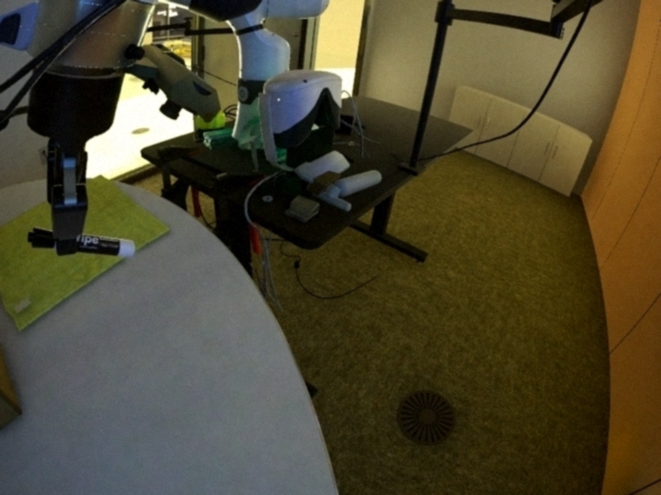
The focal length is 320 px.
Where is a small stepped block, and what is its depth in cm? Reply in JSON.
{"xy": [301, 209], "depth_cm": 53.2}
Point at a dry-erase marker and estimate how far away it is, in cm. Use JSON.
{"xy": [89, 247], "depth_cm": 25.4}
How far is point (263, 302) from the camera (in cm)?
40.1
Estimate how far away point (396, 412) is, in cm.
99.4
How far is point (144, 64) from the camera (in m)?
0.182
